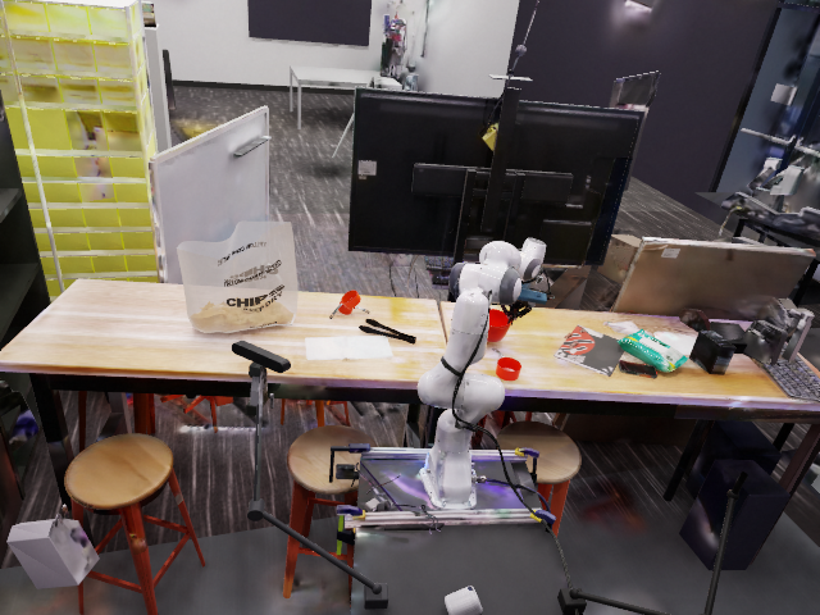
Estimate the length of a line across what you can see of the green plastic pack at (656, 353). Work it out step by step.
Actual span: about 23.0 cm
Edge pixels: (625, 335), (678, 367)
Span in pixels = sqrt((678 - 625)^2 + (367 - 335)^2) = 62 px
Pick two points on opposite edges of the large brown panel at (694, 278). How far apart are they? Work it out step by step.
Actual span: about 76.9 cm
Edge pixels: (626, 274), (795, 286)
Span in pixels = sqrt((795 - 626)^2 + (286 - 274)^2) = 169 px
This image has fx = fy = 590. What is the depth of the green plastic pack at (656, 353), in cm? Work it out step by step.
Distance from the camera = focal length * actual span / span in pixels = 590 * 23.0 / 62 = 218.9 cm
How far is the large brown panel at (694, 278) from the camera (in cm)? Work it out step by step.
Distance from the camera = focal length * actual span / span in pixels = 590 * 76.9 / 169 = 268.5 cm
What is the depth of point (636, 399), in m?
2.136
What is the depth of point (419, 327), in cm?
236.5
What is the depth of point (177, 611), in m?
2.236
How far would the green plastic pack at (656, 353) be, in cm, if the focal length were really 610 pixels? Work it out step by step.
Distance from the camera = focal length * actual span / span in pixels = 610 * 23.0 / 62 = 226.3 cm
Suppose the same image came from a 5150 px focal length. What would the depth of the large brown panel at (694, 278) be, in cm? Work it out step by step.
Distance from the camera = focal length * actual span / span in pixels = 5150 * 76.9 / 169 = 2343.4 cm
